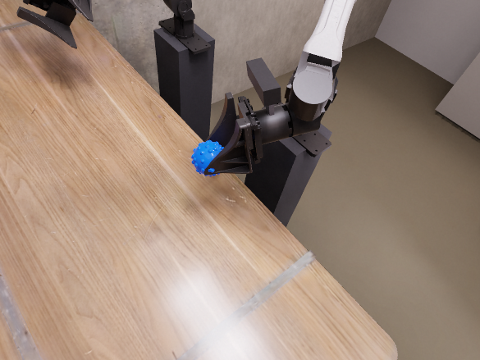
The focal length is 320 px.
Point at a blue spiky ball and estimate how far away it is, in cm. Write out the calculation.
Location: (198, 155)
Edge pixels: (194, 167), (213, 141)
Size in the image = √((213 - 194)² + (167 - 141)²) = 32 px
True size ≈ 5.3 cm
Depth = focal length × true size / size in the image = 320 × 5.3 / 32 = 53.0 cm
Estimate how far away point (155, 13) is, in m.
1.468
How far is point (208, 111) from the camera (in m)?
1.277
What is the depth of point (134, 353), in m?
0.496
